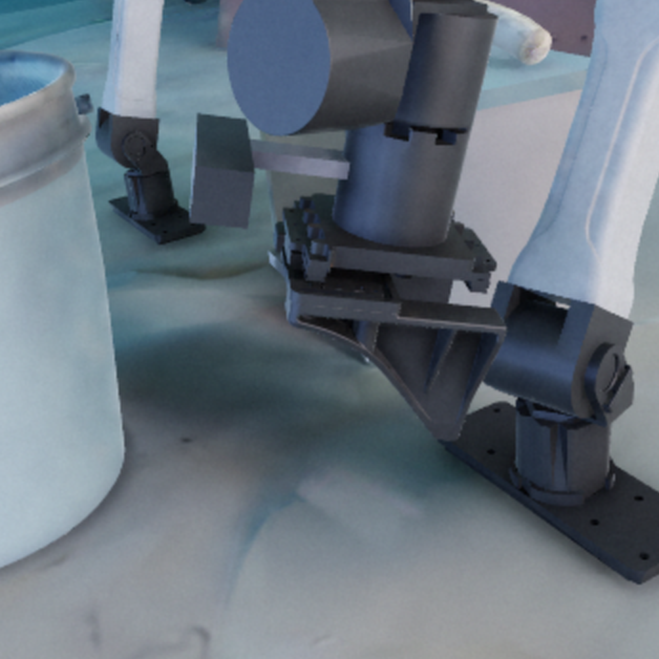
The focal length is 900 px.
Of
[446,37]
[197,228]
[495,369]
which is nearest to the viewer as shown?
[446,37]

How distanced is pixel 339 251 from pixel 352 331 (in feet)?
0.130

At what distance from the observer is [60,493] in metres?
0.621

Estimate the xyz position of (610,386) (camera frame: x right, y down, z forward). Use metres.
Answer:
(0.171, 0.035, 0.552)

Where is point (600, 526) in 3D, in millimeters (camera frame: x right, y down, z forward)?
(173, 126, 578)

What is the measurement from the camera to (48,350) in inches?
22.58

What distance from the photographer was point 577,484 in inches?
23.48

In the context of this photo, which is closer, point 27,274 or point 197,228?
point 27,274

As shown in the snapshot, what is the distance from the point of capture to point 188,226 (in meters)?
1.163

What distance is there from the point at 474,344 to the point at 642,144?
19.5 centimetres

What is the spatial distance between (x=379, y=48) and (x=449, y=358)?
15.9 centimetres

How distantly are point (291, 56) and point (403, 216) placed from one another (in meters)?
0.102

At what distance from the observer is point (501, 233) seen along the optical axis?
818 mm

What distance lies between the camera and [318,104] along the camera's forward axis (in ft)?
1.087

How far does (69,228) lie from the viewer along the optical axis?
1.887ft

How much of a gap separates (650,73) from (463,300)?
332 millimetres

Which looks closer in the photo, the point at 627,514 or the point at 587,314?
the point at 587,314

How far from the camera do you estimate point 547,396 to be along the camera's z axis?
1.791 feet

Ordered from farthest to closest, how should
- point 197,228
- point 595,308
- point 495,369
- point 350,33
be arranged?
1. point 197,228
2. point 495,369
3. point 595,308
4. point 350,33

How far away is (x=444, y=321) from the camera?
0.407 meters

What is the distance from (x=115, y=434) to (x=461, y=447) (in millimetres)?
262

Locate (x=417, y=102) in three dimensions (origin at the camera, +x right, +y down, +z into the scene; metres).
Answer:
(0.038, -0.098, 0.386)

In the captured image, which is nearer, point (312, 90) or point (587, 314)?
point (312, 90)
